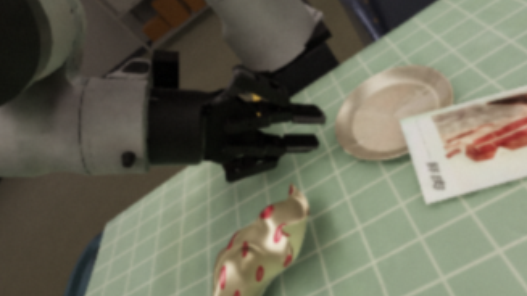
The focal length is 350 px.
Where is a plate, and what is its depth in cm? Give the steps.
Pixel: (363, 131)
Edge pixels: (350, 154), (430, 67)
Size in the image = √((430 - 350)² + (154 - 67)²) = 118 px
Real size ≈ 13.9 cm
Distance = focal length × real size / size in the image = 350 × 13.9 / 118 = 41.2 cm
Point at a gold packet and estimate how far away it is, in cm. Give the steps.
Pixel: (236, 277)
Edge pixels: (228, 242), (273, 279)
Size in the image = √((273 - 228)² + (279 - 242)²) = 58 px
Real size ≈ 5.2 cm
Distance = focal length × real size / size in the image = 350 × 5.2 / 58 = 31.4 cm
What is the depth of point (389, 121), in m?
0.400
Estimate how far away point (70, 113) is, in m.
0.276
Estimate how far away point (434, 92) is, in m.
0.391
